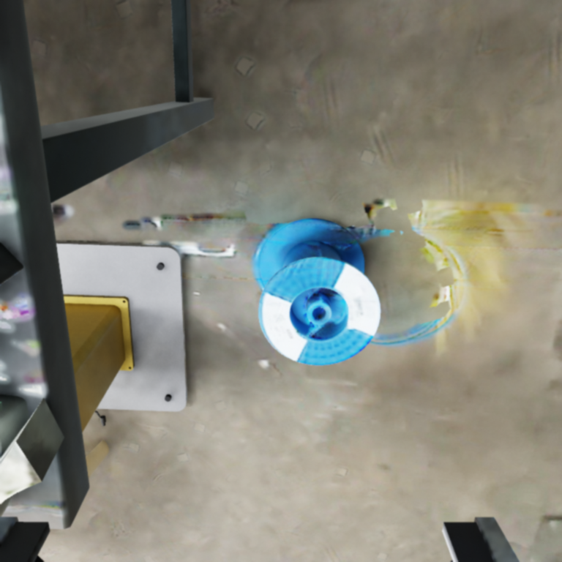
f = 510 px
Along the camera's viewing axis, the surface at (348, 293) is 937 millimeters out.
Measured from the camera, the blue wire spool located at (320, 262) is 917 millimeters away.
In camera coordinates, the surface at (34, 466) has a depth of 230 millimeters.
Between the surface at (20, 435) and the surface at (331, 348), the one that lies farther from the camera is the surface at (331, 348).
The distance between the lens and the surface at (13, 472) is 229 millimeters.
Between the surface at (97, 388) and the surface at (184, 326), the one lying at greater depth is the surface at (184, 326).
